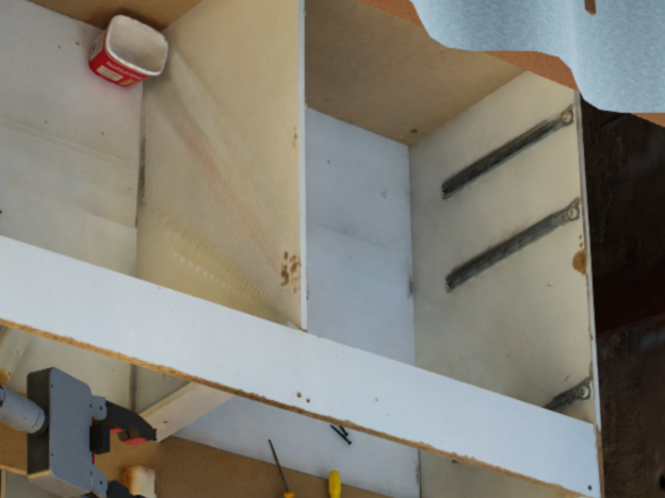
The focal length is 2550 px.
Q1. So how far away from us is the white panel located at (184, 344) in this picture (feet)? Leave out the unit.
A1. 12.8

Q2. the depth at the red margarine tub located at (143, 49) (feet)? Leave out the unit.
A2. 15.5

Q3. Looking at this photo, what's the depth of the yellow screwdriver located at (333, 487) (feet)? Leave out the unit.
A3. 15.0

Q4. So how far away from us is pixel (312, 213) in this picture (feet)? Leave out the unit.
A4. 16.0

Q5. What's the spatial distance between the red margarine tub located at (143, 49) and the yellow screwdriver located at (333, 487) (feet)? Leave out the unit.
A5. 2.9

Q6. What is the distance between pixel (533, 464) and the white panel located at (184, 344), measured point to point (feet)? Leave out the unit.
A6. 2.3

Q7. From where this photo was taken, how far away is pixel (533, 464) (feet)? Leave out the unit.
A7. 14.0

